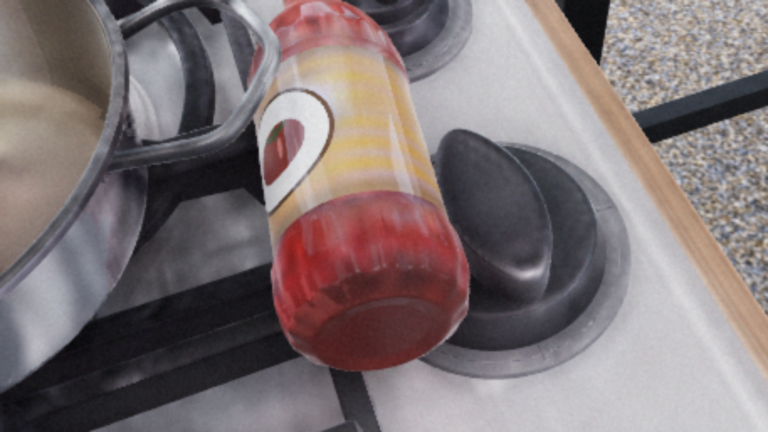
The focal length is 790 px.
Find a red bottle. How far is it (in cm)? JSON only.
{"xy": [397, 271], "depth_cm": 12.1}
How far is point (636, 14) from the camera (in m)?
0.967
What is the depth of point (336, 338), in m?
0.129
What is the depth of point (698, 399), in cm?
15.2
